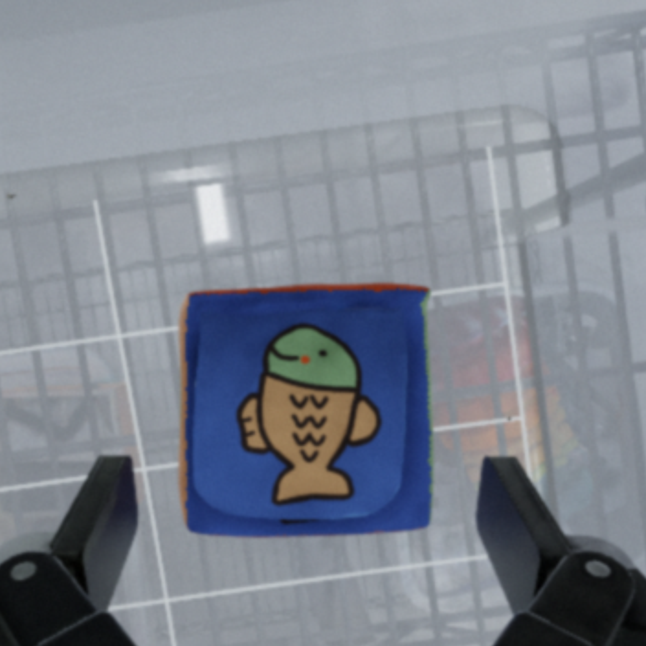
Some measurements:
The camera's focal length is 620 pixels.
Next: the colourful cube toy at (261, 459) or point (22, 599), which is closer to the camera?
point (22, 599)
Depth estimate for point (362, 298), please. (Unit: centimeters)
19.1 cm
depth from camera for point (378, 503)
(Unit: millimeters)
188 mm
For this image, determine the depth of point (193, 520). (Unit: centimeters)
18.9 cm
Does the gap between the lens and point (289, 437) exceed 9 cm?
yes
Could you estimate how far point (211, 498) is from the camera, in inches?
7.3 in
